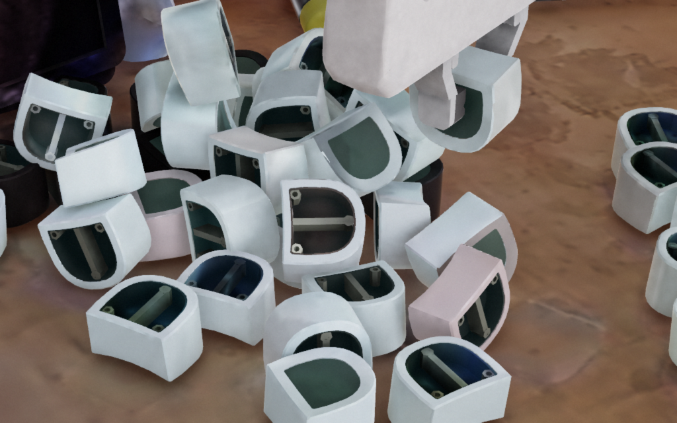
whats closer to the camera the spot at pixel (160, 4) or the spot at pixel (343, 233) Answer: Between the spot at pixel (160, 4) and the spot at pixel (343, 233), the one closer to the camera is the spot at pixel (343, 233).
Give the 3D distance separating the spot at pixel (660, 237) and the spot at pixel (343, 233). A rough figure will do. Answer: The spot at pixel (343, 233) lies at a distance from the spot at pixel (660, 237) of about 16 cm.
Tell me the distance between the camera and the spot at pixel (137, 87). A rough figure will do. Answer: The spot at pixel (137, 87) appears at a camera distance of 113 cm.
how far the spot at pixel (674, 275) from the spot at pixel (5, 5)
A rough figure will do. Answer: The real-world distance between the spot at pixel (674, 275) and the spot at pixel (5, 5) is approximately 42 cm.
